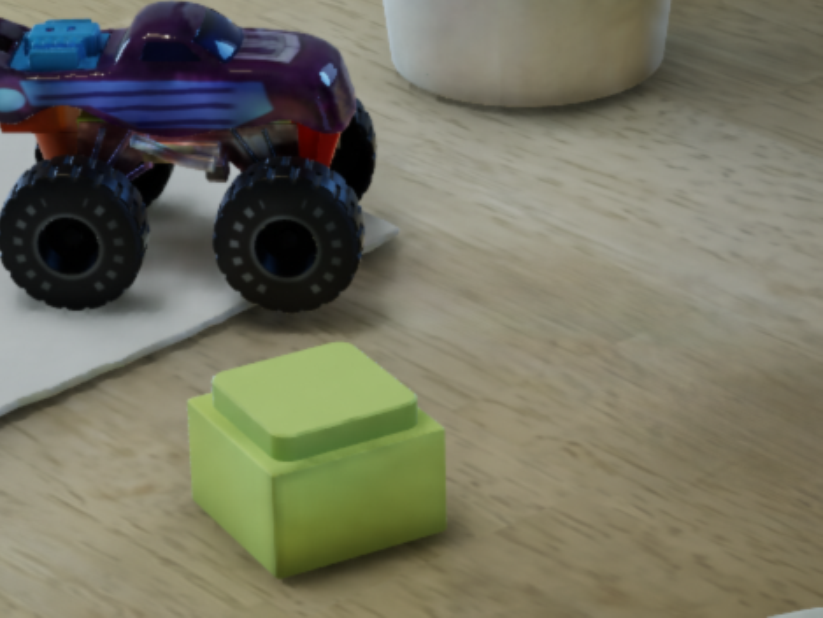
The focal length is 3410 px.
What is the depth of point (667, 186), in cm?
68.2
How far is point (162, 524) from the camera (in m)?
0.565
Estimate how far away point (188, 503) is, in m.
0.571
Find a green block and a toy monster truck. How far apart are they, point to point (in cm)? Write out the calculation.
Green block: at (357, 439), depth ≈ 54.5 cm
Toy monster truck: at (279, 127), depth ≈ 62.9 cm
Gap across the image ≈ 5.5 cm
Depth gap = 62.9 − 54.5 = 8.4 cm
Total distance = √(gap across the image² + depth gap²) = √(5.5² + 8.4²) = 10.0 cm
